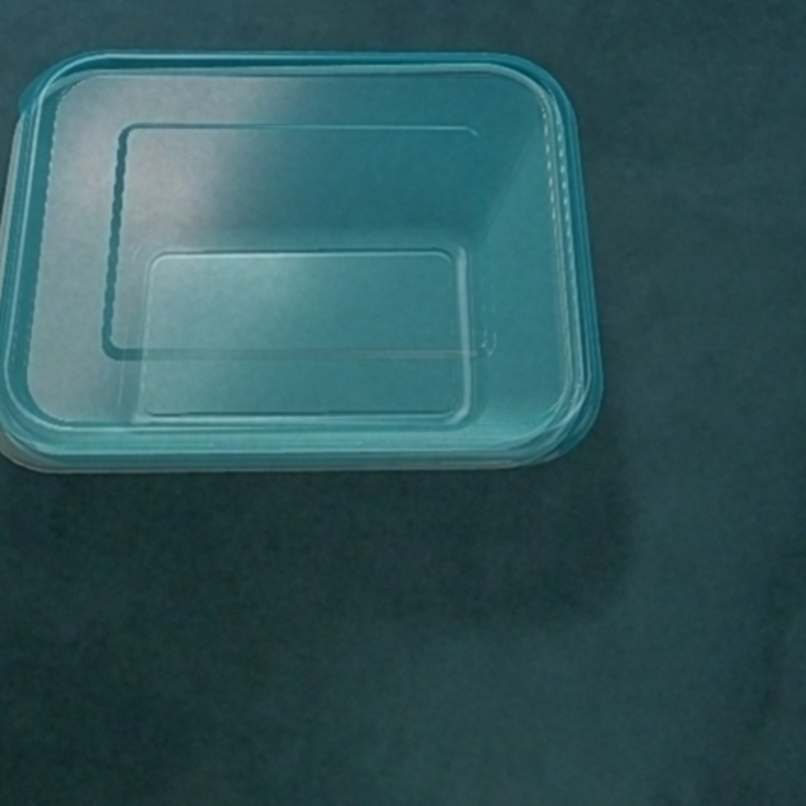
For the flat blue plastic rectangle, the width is 0.140 m.
